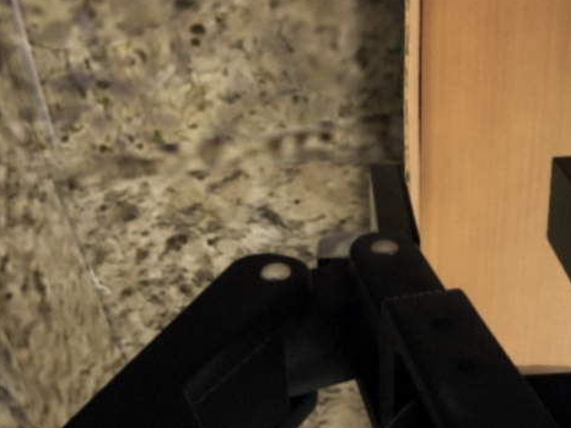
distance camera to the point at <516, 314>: 14 inches.
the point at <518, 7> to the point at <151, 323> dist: 9 inches.
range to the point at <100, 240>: 14 inches.
